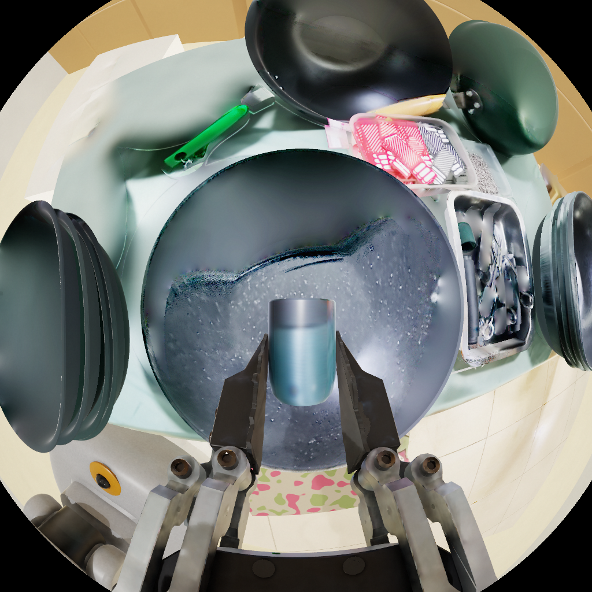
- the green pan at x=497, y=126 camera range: 24cm
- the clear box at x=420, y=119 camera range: 26cm
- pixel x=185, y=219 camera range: 22cm
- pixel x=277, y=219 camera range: 27cm
